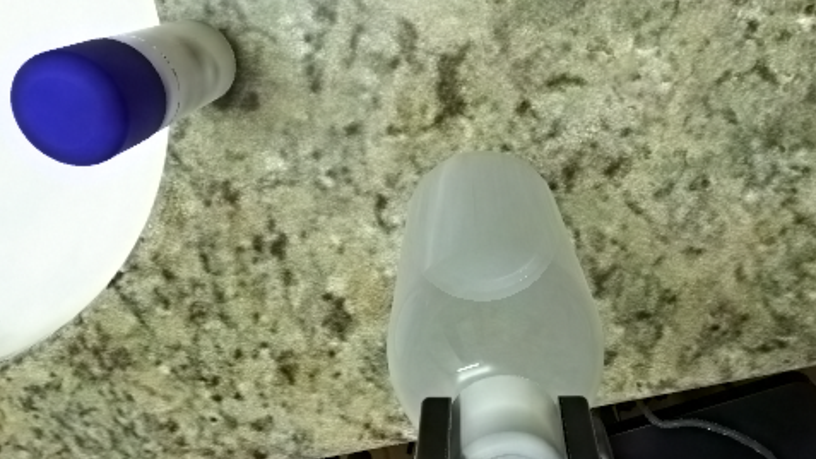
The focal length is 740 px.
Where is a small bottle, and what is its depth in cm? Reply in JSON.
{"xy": [197, 57], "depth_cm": 29.0}
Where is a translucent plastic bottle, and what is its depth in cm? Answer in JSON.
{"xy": [500, 302], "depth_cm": 17.7}
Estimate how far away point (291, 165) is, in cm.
35.4
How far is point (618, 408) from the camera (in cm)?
64.8
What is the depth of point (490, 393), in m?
0.164
